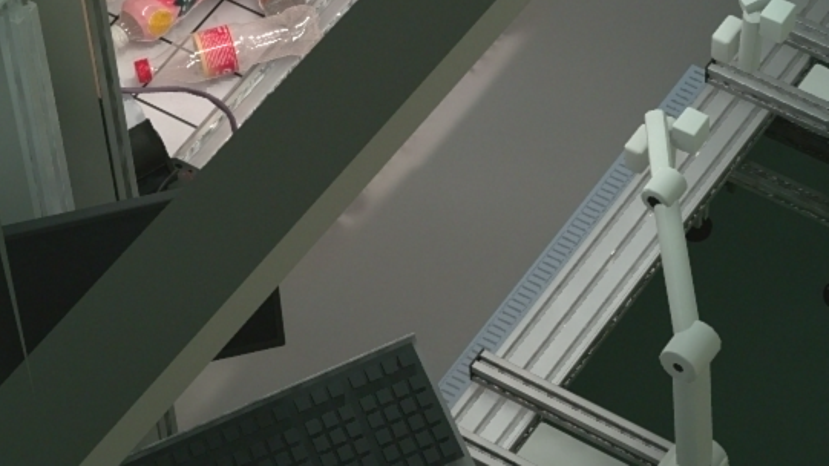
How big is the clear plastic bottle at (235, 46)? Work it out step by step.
Real size: about 22.2 cm
Endpoints: (147, 69), (317, 26)
Size in the image = sqrt((317 - 147)^2 + (69 - 26)^2) = 175 px
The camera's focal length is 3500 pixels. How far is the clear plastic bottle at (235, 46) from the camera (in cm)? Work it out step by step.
Distance = focal length * real size / size in the image = 3500 * 22.2 / 175 = 444.0 cm
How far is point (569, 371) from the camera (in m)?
4.136
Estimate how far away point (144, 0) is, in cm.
447.9
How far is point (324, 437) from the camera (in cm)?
361.2
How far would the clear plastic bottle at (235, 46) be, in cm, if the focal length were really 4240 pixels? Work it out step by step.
Distance = focal length * real size / size in the image = 4240 * 22.2 / 175 = 537.9 cm
